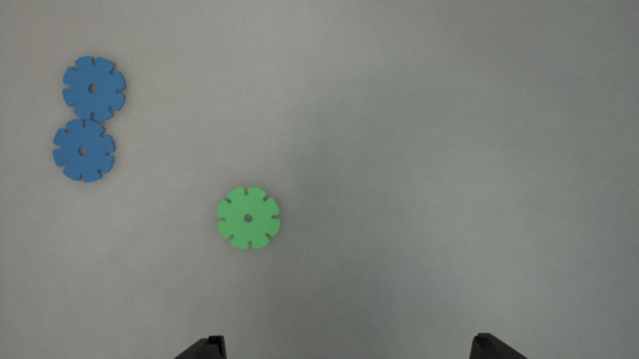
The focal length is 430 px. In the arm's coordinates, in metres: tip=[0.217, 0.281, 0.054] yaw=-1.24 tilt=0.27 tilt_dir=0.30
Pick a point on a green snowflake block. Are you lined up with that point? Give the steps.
Green snowflake block: at (237, 210)
Going straight down, the gripper lands at: (342, 226)
Offset right in the image ≈ -0.054 m
Offset up in the image ≈ 0.010 m
Image right, in the arm's axes = (cos(yaw), sin(yaw)) = (cos(-1.24), sin(-1.24)) = (0.325, -0.946)
Image up, in the arm's axes = (-sin(yaw), cos(yaw)) = (0.946, 0.325)
Move = offset right × image right + offset up × image up = -0.054 × (0.325, -0.946) + 0.010 × (0.946, 0.325) = (-0.008, 0.054) m
Target = tip + move = (0.217, 0.281) + (-0.008, 0.054) = (0.209, 0.335) m
Distance to move = √((-0.008)² + 0.054²) = 0.055 m
Lined up (within 0.02 m)? 0.055 ≥ 0.02, so no
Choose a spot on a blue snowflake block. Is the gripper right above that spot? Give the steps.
Blue snowflake block: at (93, 144)
Going straight down, the gripper lands at: (342, 226)
Offset right in the image ≈ -0.127 m
Offset up in the image ≈ 0.048 m
Image right, in the arm's axes = (cos(yaw), sin(yaw)) = (cos(-1.24), sin(-1.24)) = (0.325, -0.946)
Image up, in the arm's axes = (-sin(yaw), cos(yaw)) = (0.946, 0.325)
Move = offset right × image right + offset up × image up = -0.127 × (0.325, -0.946) + 0.048 × (0.946, 0.325) = (0.004, 0.136) m
Target = tip + move = (0.217, 0.281) + (0.004, 0.136) = (0.221, 0.417) m
Distance to move = √(0.004² + 0.136²) = 0.136 m
Lined up (within 0.02 m)? 0.136 ≥ 0.02, so no
